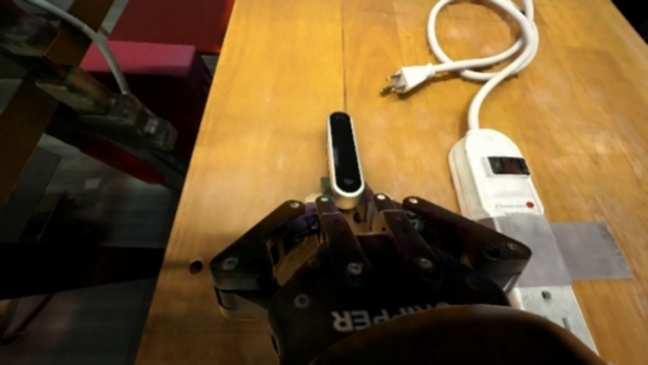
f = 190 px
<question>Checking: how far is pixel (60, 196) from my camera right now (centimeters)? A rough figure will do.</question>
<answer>77 cm or so.</answer>
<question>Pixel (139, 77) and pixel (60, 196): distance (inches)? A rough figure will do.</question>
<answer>About 36 in apart.</answer>
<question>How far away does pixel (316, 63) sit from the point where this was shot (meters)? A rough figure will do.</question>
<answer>It's roughly 0.23 m from the lens.</answer>
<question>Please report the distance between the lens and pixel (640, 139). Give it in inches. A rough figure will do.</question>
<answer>9 in.</answer>
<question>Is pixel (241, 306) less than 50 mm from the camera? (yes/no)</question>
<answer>no</answer>
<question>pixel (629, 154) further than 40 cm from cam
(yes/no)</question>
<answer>no</answer>
